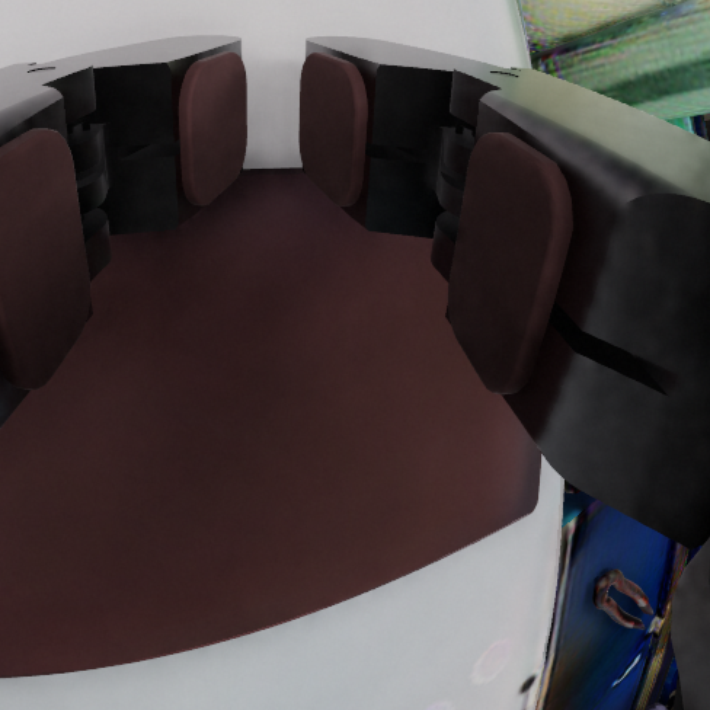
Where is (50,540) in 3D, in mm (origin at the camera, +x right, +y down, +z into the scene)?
(-78, 53, 132)

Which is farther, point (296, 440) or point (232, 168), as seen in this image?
point (296, 440)

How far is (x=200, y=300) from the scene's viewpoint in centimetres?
14.4

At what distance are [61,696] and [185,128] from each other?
0.173 meters

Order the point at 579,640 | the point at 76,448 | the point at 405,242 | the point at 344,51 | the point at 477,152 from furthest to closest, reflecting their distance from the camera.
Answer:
the point at 579,640 → the point at 405,242 → the point at 76,448 → the point at 344,51 → the point at 477,152

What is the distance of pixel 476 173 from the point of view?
0.225 ft

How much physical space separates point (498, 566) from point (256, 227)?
0.181m

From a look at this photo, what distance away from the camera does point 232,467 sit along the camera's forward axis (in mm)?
157

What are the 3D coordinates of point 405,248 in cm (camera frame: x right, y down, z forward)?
(1.6, -3.3, 17.7)

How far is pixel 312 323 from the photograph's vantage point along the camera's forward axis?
0.163 metres

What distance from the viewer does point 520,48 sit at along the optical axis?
8.02 inches

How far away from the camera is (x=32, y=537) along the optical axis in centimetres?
13.0

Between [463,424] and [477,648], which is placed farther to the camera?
[477,648]

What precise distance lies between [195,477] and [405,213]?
9.2 cm

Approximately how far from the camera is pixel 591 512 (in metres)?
0.280

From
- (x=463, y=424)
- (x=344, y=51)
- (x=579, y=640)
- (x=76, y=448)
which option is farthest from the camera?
(x=579, y=640)

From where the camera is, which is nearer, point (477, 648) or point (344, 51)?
point (344, 51)

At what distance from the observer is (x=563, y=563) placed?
0.901 feet

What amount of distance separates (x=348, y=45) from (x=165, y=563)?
0.471 ft

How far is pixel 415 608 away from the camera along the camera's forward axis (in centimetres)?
21.5

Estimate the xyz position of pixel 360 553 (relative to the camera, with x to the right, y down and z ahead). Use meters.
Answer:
(0.004, 0.068, 0.188)

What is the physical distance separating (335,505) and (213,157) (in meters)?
0.115

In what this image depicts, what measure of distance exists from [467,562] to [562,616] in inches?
4.32
